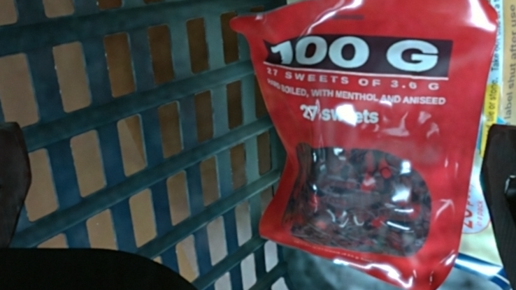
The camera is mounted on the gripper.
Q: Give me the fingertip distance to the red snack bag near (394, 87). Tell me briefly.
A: Roughly 117 millimeters.
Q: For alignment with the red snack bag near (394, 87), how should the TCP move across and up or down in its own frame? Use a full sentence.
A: It's 53 millimeters to the right and 22 millimeters down in the gripper's frame.
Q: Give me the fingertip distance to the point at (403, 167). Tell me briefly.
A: Roughly 137 millimeters.
